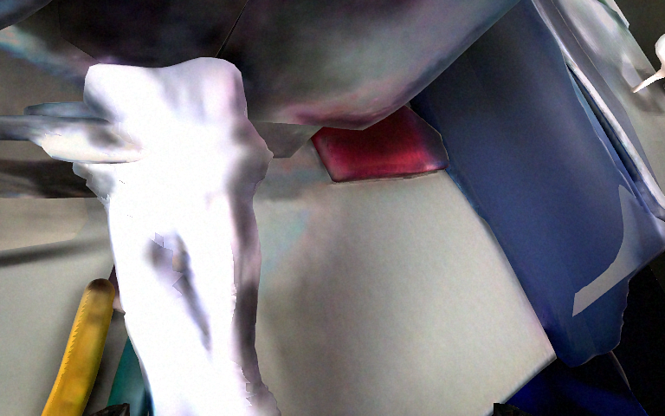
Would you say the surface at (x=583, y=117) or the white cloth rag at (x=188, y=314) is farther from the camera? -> surface at (x=583, y=117)
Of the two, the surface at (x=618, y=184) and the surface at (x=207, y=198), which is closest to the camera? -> surface at (x=207, y=198)
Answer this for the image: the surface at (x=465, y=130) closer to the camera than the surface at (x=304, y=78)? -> no
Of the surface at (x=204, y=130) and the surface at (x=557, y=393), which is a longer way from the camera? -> surface at (x=557, y=393)
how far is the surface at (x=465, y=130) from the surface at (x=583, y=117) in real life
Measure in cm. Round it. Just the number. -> 36
